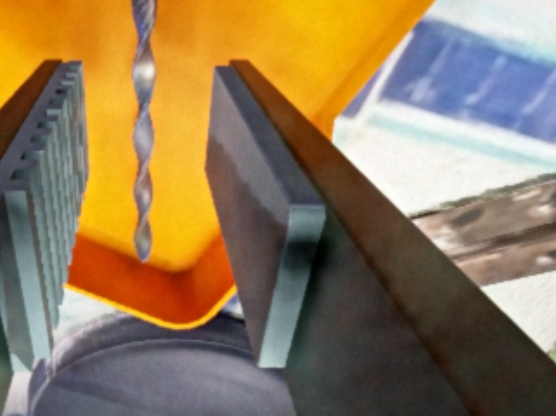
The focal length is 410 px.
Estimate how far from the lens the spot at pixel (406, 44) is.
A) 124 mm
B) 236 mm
A
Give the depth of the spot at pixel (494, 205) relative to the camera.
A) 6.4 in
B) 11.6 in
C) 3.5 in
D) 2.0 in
A
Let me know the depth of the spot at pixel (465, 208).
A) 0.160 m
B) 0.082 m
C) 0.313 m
A
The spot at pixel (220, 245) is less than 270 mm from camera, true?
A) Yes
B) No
A
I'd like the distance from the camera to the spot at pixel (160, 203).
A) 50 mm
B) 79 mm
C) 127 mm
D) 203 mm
C
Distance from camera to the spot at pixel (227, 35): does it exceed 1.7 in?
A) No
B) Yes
B
